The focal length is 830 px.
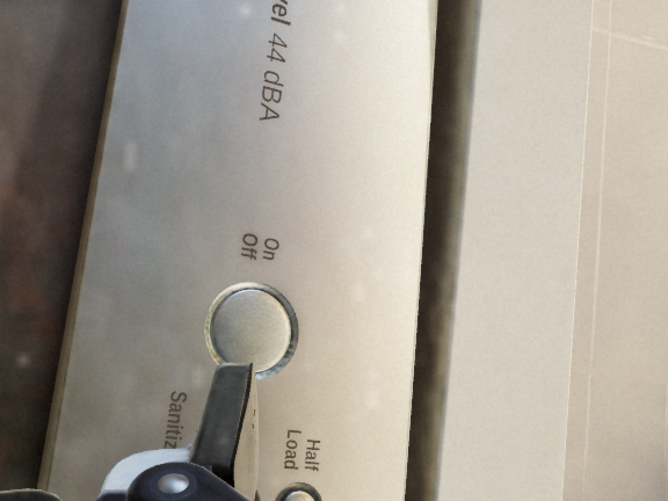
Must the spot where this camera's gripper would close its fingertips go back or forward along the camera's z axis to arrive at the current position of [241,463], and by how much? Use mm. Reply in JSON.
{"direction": "back", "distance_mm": 41}

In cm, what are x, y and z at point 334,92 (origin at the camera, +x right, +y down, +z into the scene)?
(0.0, -4.3, 22.4)

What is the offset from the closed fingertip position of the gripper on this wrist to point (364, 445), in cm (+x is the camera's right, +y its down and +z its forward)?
(-1.8, 2.4, 4.2)

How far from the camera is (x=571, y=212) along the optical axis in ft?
0.79

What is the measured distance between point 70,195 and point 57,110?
0.070 feet

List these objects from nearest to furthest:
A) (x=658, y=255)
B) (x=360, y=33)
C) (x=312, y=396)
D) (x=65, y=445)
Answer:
(x=65, y=445) → (x=312, y=396) → (x=360, y=33) → (x=658, y=255)

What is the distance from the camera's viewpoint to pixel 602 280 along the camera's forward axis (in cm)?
95.3

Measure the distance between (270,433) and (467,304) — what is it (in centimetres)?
6.6

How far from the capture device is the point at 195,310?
19.6 cm

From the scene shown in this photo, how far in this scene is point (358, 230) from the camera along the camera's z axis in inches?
8.67

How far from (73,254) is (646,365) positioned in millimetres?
873

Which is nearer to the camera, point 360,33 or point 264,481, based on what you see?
point 264,481

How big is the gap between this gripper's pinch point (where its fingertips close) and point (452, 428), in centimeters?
5.8

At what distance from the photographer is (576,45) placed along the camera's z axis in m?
0.25

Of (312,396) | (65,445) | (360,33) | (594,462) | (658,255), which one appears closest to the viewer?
(65,445)

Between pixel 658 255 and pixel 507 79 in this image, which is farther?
pixel 658 255

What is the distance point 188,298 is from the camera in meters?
0.20

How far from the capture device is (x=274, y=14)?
0.722 feet

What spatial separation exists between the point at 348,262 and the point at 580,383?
771 mm

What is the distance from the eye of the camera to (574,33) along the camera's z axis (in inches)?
9.89

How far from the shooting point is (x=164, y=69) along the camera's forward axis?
20.5cm

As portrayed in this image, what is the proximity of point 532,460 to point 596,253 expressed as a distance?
77.0 cm

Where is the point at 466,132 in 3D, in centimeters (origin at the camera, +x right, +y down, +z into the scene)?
(3.8, -3.3, 23.6)

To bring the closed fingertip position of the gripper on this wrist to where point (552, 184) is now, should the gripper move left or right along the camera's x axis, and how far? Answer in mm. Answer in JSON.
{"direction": "right", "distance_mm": 37}

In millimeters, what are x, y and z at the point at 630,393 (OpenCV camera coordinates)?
(333, 161, 943)

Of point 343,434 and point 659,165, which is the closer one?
point 343,434

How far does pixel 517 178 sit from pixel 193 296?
0.329ft
